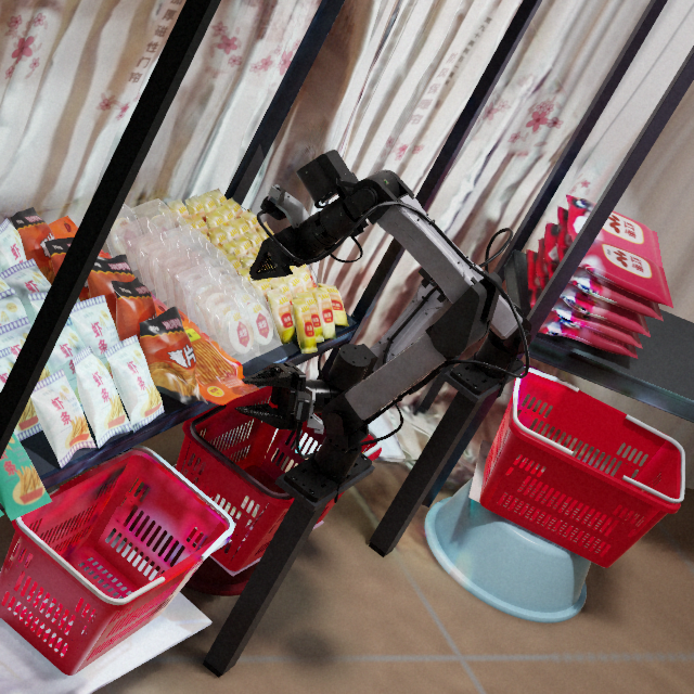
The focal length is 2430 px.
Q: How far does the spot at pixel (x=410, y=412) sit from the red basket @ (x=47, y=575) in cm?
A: About 159cm.
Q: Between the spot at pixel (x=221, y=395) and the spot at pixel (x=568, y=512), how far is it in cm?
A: About 107cm.
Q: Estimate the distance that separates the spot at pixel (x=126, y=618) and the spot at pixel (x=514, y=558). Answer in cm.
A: About 113cm.
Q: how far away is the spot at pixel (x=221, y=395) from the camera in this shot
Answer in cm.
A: About 407cm.
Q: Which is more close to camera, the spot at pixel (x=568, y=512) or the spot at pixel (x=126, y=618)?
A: The spot at pixel (x=126, y=618).
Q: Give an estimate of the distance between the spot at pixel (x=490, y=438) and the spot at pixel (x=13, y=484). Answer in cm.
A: About 189cm.
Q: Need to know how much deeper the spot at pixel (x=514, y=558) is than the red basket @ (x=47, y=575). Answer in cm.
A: About 98cm.
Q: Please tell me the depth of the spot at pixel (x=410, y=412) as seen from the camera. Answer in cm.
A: About 523cm.
